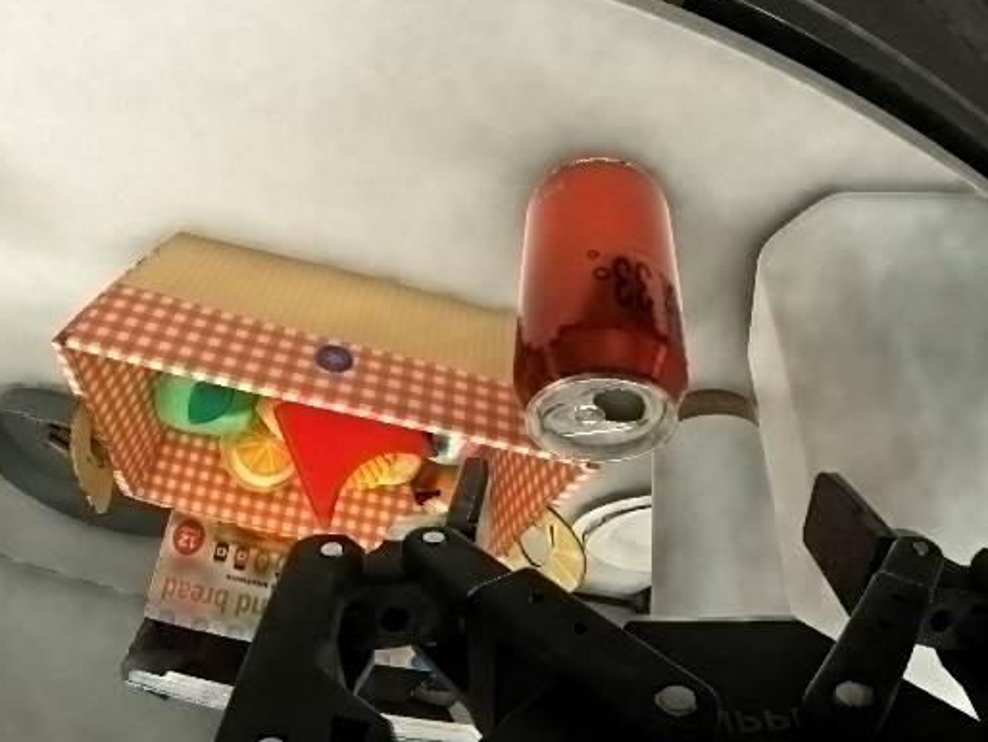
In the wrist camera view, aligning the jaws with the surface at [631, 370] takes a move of 0.002 meters to the left and 0.018 meters up.
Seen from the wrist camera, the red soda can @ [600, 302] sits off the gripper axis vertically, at 0.038 meters up.
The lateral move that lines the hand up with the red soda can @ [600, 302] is 0.012 meters to the left.
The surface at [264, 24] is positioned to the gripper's left.
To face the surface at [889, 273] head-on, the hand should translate 0.109 meters to the right and 0.051 meters up.
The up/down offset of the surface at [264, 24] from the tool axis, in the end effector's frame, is 0.152 meters up.
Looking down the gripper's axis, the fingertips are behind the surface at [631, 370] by 0.041 meters.
